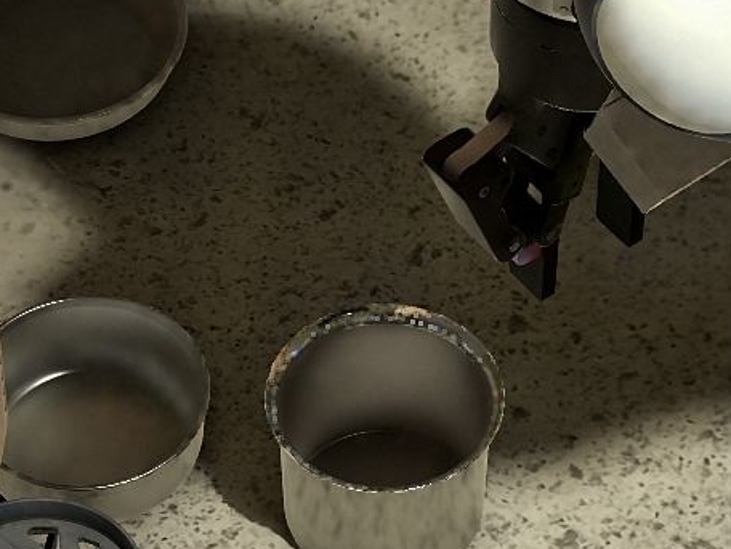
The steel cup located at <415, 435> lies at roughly 5.5 feet from the camera.
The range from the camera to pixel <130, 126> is 5.9 feet.
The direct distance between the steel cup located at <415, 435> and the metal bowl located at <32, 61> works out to 1.0 feet.
